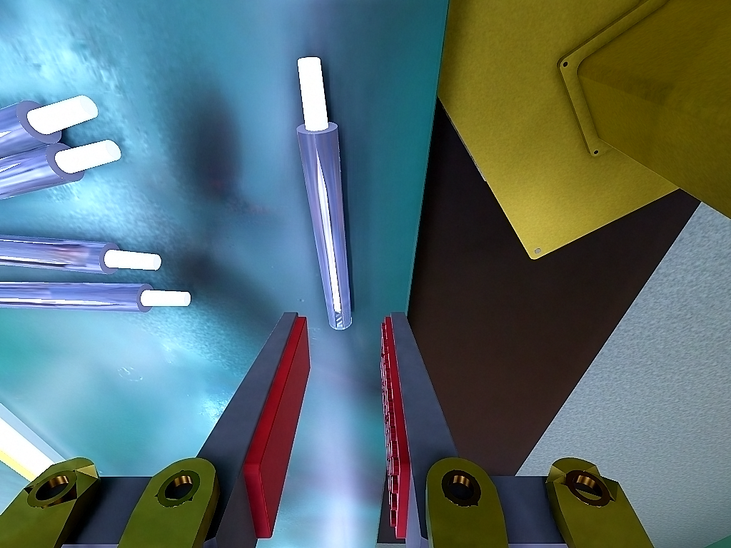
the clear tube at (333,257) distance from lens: 17.0 cm
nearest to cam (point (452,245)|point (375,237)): point (375,237)
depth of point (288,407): 8.8 cm
